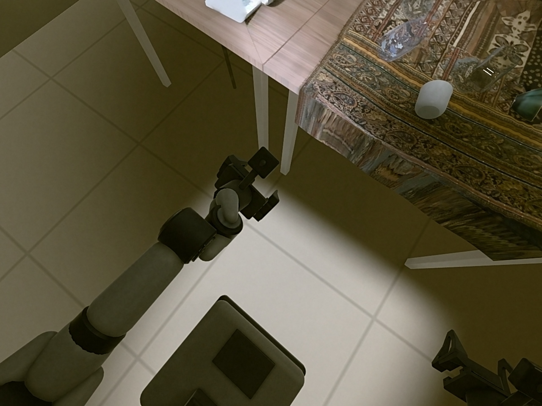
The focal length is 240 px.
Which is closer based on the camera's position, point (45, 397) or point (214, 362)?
point (45, 397)

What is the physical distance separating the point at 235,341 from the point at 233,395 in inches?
7.15

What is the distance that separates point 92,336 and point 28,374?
0.250 feet

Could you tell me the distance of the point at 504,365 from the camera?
443 millimetres

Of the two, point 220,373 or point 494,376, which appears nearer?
point 494,376

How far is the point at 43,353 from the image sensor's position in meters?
0.285

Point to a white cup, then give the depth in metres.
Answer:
(425, 106), 0.587 metres

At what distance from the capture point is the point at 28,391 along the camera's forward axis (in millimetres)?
274

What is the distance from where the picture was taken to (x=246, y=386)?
2.992 ft

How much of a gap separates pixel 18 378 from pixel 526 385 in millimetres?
642

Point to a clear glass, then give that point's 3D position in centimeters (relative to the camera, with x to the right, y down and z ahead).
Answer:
[477,82], at (54.2, -31.6, 63.6)

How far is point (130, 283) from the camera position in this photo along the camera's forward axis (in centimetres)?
30.5

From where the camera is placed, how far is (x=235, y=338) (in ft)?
3.143

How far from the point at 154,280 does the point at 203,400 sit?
2.688 feet

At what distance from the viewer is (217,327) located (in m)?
0.974

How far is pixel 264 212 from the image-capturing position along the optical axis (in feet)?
1.637

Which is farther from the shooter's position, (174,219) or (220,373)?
(220,373)

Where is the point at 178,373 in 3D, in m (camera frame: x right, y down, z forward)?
(-0.353, 0.653, 0.928)

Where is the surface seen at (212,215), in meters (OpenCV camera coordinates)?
(-0.088, 0.019, 0.367)
